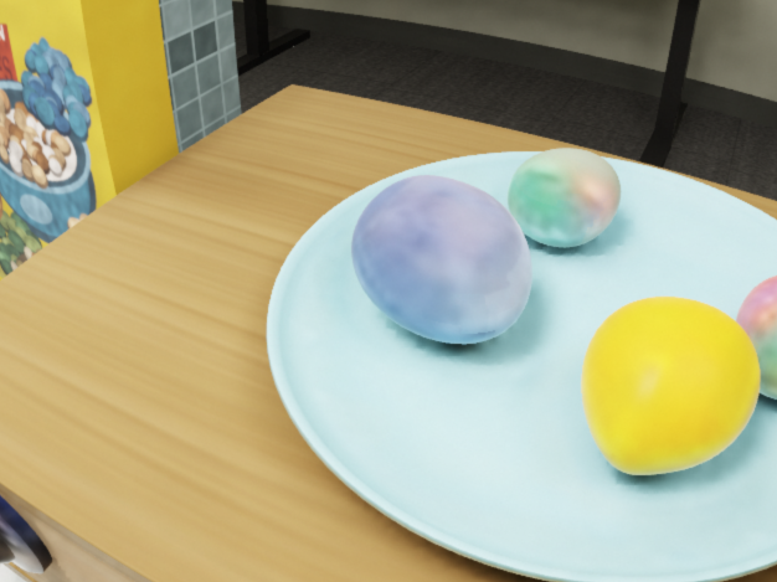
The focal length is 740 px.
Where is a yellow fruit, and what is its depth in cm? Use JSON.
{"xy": [669, 353], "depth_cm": 21.5}
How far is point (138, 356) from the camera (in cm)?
27.4
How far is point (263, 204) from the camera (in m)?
0.365
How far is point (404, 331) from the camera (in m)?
0.291
